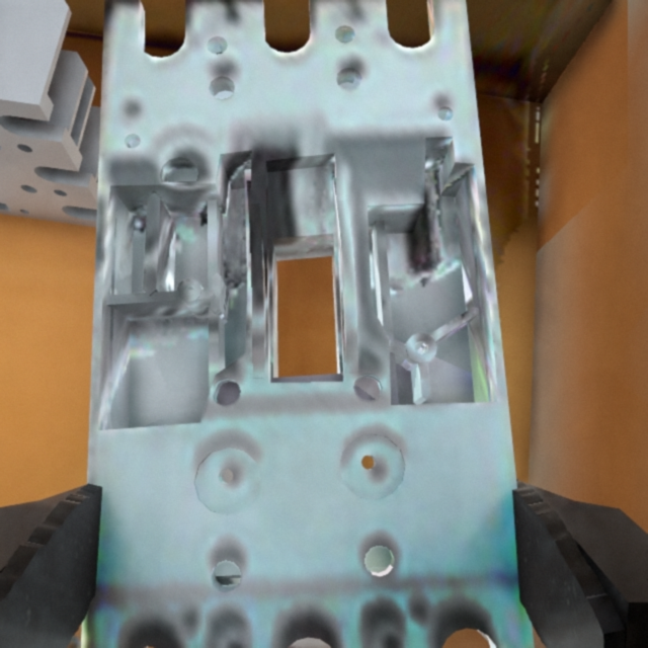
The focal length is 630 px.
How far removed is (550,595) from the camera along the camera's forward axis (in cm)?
9.1

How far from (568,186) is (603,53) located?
0.043 m

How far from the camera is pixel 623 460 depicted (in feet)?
0.513

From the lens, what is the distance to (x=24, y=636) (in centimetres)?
8.1

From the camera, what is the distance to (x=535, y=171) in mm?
246

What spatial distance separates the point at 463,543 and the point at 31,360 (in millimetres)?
163

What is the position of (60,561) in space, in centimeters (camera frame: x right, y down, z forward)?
(-3.9, 3.5, 9.1)

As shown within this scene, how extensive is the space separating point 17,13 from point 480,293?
0.142m

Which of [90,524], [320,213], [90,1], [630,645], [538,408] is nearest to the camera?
[630,645]

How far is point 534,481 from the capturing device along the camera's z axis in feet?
0.679

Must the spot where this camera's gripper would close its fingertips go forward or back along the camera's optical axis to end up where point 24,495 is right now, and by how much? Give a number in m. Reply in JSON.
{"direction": "forward", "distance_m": 0.062}

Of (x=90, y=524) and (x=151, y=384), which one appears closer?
(x=90, y=524)

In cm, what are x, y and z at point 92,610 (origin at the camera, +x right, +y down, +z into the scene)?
(-3.9, 4.8, 10.5)

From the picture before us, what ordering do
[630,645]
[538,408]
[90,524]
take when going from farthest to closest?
[538,408] > [90,524] > [630,645]

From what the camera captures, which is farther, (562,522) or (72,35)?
(72,35)

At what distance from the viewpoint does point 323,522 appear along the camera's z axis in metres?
0.108

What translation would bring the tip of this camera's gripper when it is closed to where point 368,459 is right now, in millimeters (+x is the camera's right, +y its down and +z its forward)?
(17, 11, 72)

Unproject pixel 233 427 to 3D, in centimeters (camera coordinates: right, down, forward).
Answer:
(-1.6, 1.9, 11.2)

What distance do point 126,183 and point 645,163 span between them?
5.28 inches

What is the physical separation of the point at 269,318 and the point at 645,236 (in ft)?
0.344

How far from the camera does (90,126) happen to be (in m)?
0.209

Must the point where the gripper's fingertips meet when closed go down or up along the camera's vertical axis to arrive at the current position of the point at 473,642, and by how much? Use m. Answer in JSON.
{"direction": "down", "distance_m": 0.065}

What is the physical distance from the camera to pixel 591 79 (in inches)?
8.31

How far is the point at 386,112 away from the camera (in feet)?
0.411

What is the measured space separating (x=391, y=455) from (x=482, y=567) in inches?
0.95

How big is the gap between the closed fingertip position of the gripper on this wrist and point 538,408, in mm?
107

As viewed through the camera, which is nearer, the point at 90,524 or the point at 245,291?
the point at 90,524
